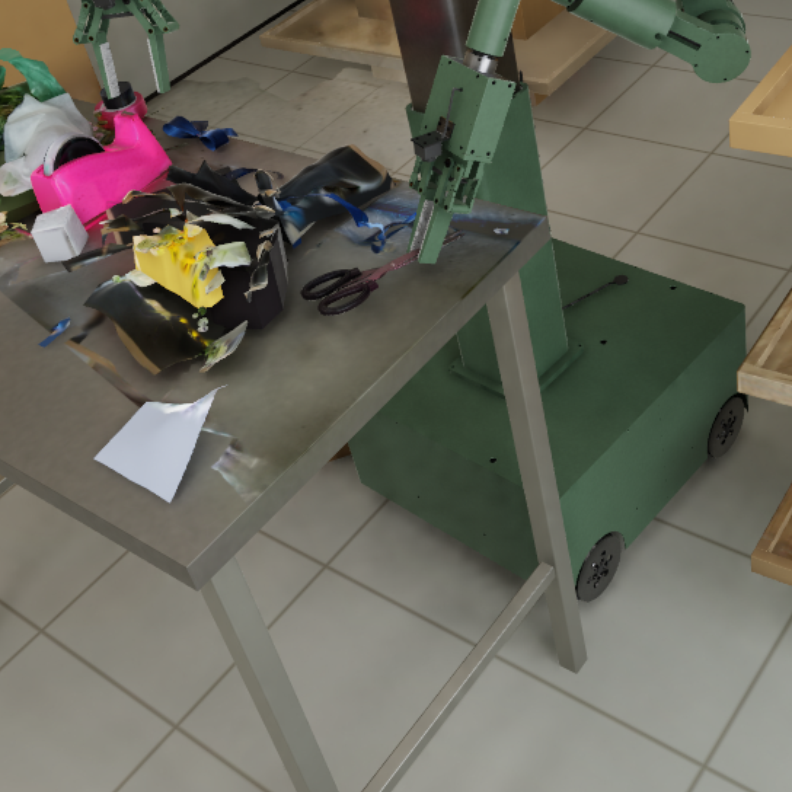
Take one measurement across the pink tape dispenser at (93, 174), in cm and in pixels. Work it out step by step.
True size ~ 19.0 cm
Opposite edges: (41, 209), (154, 135)
Size in pixels = sqrt((154 - 41)**2 + (209 - 135)**2) = 135 px
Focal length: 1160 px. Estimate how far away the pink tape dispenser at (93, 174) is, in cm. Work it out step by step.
Distance = focal length * true size / size in pixels = 1160 * 19.0 / 135 = 163.3 cm
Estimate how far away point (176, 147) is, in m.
1.76
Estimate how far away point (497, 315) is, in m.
1.49
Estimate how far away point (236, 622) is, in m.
1.20
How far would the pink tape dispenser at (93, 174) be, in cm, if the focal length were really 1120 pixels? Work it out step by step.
Distance = focal length * true size / size in pixels = 1120 * 19.0 / 135 = 157.6 cm
